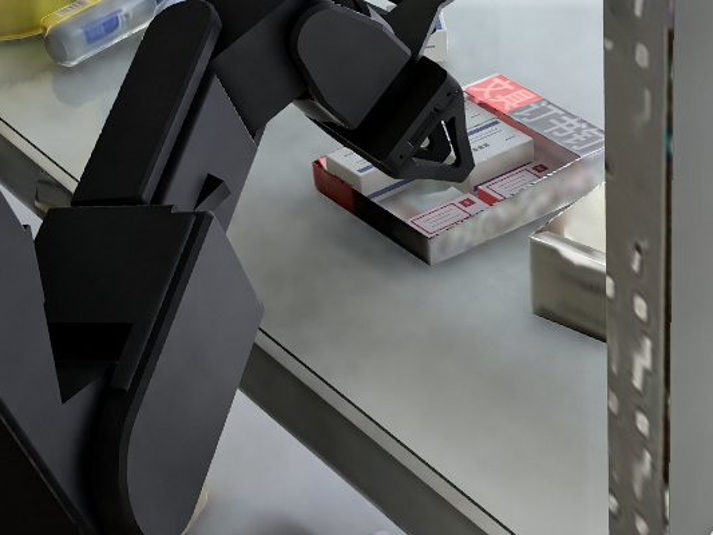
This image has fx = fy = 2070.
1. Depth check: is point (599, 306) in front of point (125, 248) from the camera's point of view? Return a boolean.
false
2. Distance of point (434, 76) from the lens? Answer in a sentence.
It's 118.5 centimetres away.
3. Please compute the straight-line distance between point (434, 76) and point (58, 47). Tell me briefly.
Approximately 44.3 centimetres.
